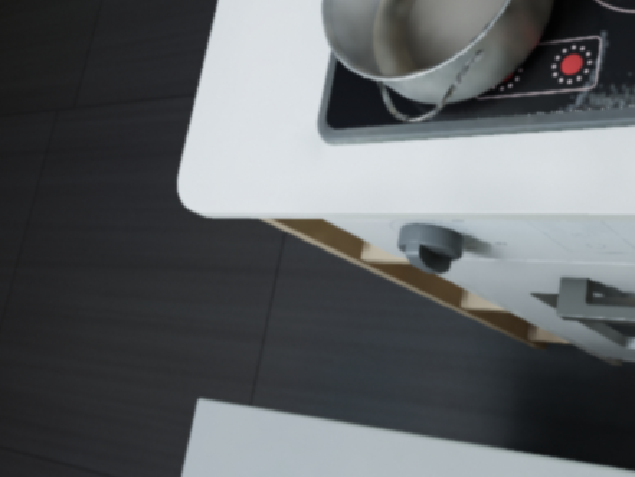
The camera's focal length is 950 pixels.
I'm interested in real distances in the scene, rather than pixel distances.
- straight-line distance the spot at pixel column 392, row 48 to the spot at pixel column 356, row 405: 69.4 cm
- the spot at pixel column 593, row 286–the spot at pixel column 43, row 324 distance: 114.6 cm
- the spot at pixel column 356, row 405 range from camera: 116.4 cm
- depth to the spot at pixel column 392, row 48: 54.6 cm
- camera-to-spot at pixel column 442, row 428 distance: 108.6 cm
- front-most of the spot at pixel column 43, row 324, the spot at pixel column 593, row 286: The spot at pixel column 593, row 286
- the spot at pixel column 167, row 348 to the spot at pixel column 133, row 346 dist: 7.4 cm
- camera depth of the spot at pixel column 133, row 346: 143.1 cm
